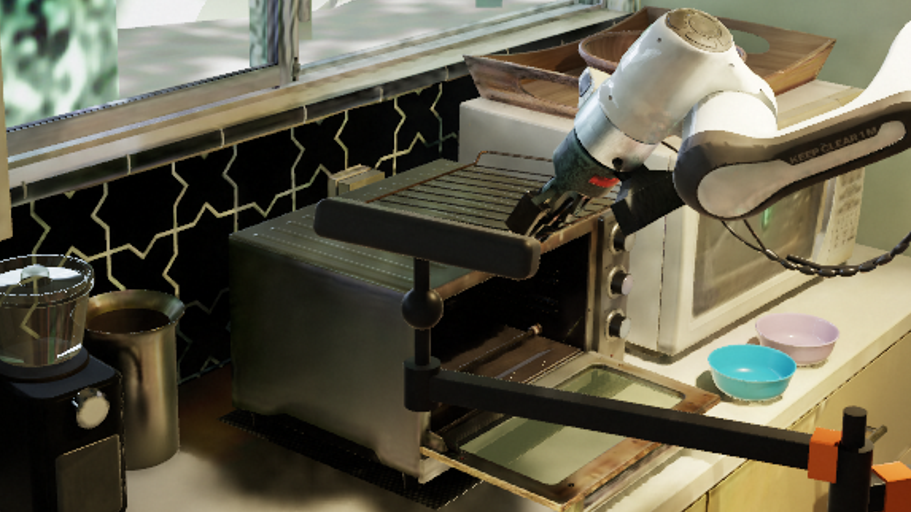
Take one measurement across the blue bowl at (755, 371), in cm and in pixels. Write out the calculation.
True size ≈ 10.4 cm
Edges: (710, 368), (791, 377)
Size in the image = sqrt((791 - 710)^2 + (377 - 368)^2) = 81 px
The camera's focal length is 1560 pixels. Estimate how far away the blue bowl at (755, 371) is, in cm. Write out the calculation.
Depth = focal length * true size / size in the image = 1560 * 10.4 / 81 = 200.3 cm
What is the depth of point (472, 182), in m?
2.088
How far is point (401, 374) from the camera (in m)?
1.745
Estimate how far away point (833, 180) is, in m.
2.375
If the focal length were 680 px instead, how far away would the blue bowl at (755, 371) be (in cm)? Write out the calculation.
Depth = focal length * true size / size in the image = 680 * 10.4 / 81 = 87.3 cm
